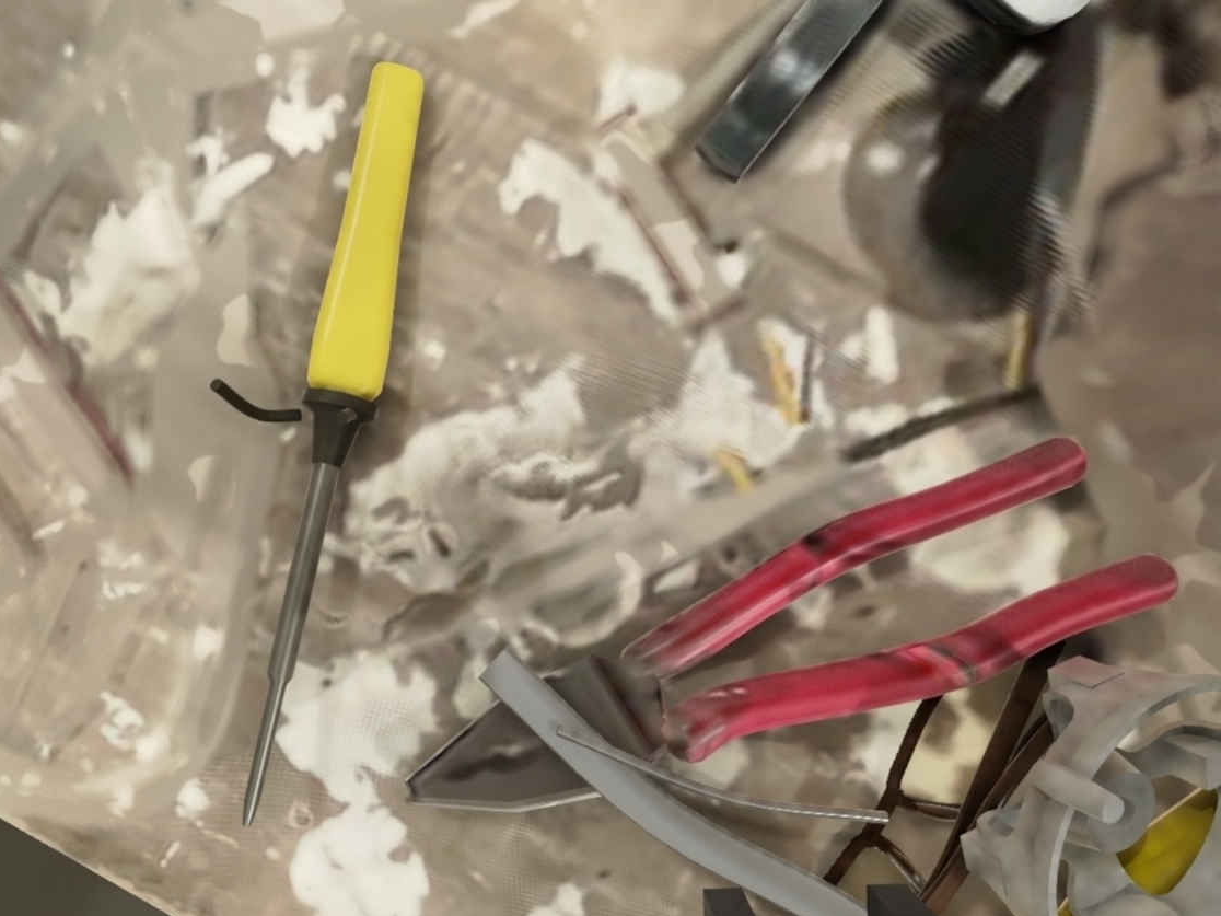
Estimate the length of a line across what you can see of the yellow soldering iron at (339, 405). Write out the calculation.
Real span: about 20.1 cm
Edges: (269, 764), (406, 66)
Apparent span = sqrt((406 - 269)^2 + (764 - 66)^2) = 711 px
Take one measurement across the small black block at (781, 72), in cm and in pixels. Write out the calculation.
Real span: about 1.6 cm
Edges: (762, 57), (808, 93)
Apparent span = sqrt((808 - 762)^2 + (93 - 57)^2) = 58 px
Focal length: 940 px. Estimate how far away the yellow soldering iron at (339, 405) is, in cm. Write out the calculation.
Depth = focal length * real span / apparent span = 940 * 20.1 / 711 = 26.6 cm
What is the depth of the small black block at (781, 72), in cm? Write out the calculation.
Depth = focal length * real span / apparent span = 940 * 1.6 / 58 = 25.9 cm
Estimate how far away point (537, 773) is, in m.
0.262
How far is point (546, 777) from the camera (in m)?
0.261
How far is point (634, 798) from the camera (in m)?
0.255
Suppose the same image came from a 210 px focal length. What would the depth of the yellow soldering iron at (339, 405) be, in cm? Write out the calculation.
Depth = focal length * real span / apparent span = 210 * 20.1 / 711 = 5.9 cm
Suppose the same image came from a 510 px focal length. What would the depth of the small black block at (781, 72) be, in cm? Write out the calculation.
Depth = focal length * real span / apparent span = 510 * 1.6 / 58 = 14.1 cm
